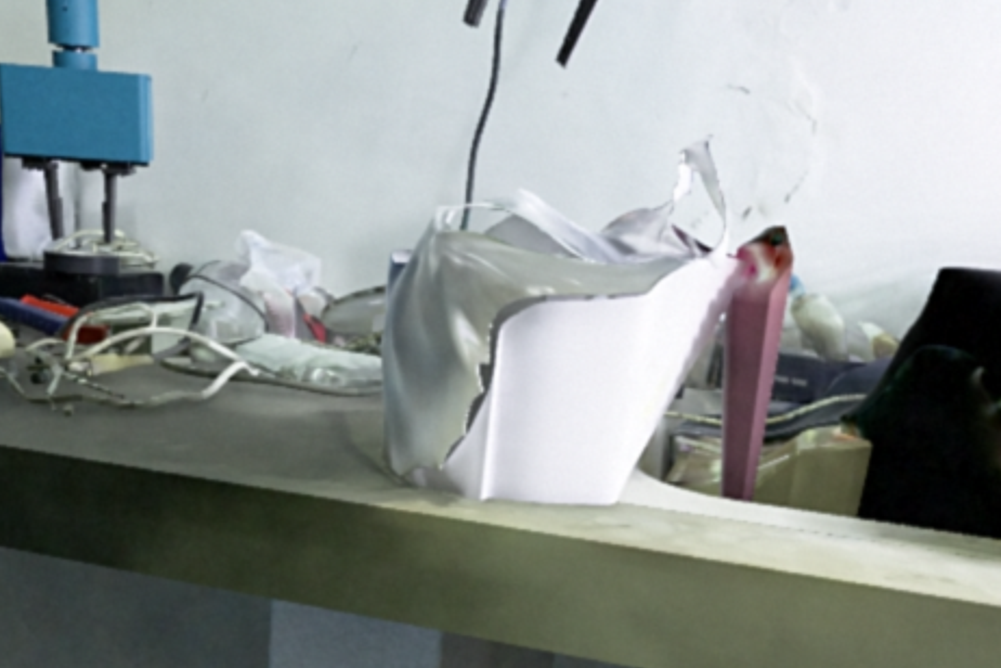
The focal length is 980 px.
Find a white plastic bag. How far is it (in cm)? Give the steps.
Location: (562, 402)
Edges: (383, 392), (729, 300)
Size in pixels = √((729 − 383)² + (392 − 300)²) = 358 px
Actual size ≈ 20.0 cm
Distance from the camera = focal length × actual size ÷ size in pixels = 980 × 20.0 ÷ 358 = 54.7 cm
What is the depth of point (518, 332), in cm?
50.1
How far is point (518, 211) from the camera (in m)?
0.587
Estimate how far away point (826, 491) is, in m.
0.630
